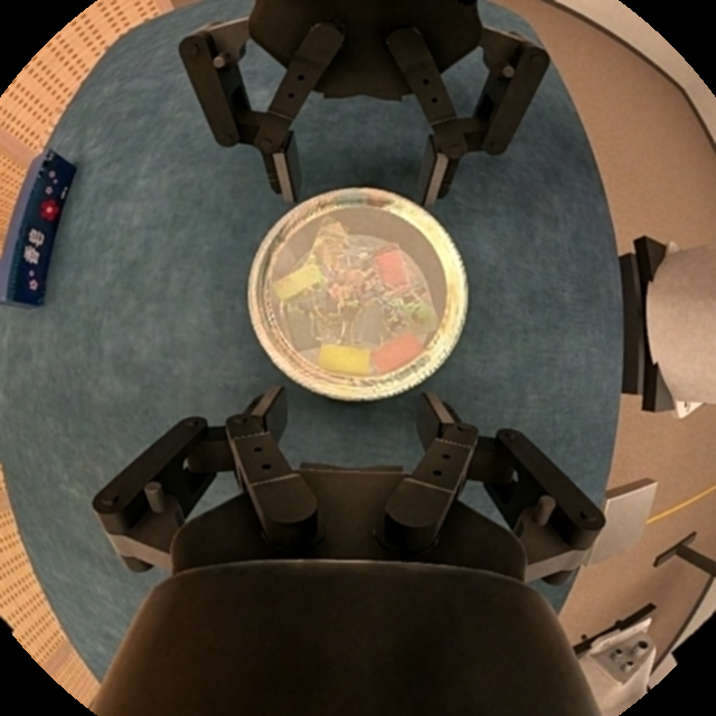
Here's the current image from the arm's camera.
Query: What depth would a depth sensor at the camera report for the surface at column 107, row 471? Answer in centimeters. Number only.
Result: 19
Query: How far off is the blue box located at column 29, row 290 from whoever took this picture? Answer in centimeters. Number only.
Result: 16
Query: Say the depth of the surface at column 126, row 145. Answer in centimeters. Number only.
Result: 19
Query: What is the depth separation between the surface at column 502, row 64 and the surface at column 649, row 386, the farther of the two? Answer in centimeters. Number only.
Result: 13
